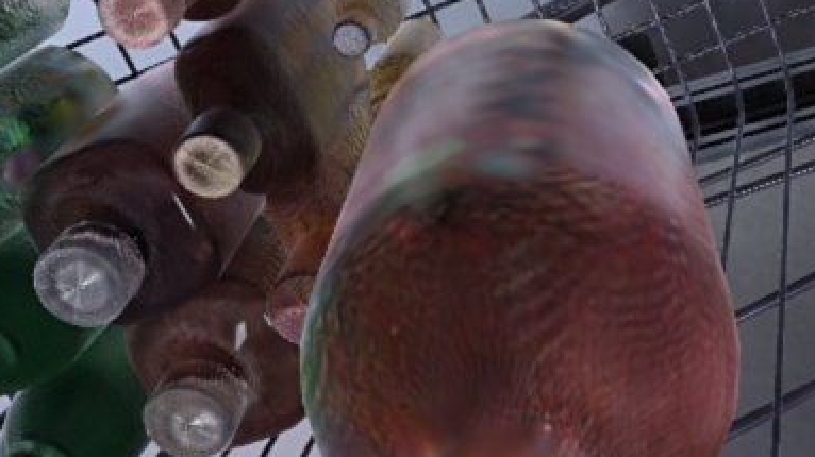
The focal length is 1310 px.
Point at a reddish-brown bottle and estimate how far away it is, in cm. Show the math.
Location: (552, 245)
Edges: (302, 394), (737, 394)
Apparent size = 737 - 302 = 435 px
Actual size: about 6.7 cm
Depth = focal length * actual size / apparent size = 1310 * 6.7 / 435 = 20.2 cm
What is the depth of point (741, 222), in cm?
71.7
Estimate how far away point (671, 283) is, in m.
0.193
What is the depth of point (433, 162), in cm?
20.8
